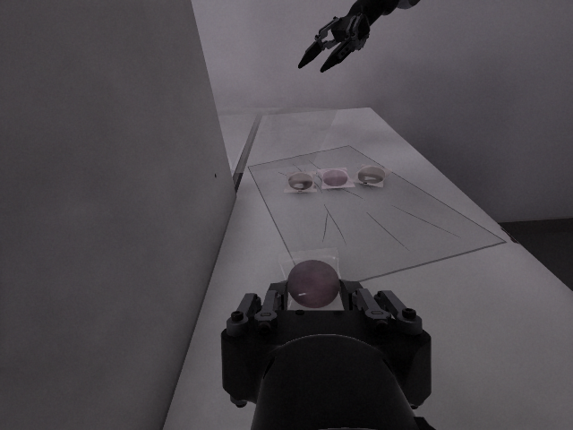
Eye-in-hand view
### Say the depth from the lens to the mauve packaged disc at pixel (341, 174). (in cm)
46.3 centimetres.

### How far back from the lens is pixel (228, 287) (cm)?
29.9 centimetres.

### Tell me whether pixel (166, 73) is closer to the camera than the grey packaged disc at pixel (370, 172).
Yes.

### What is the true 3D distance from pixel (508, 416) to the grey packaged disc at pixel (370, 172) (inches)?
14.0 inches.

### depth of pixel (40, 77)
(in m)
0.113 metres.

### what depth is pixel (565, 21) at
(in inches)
31.3 inches.

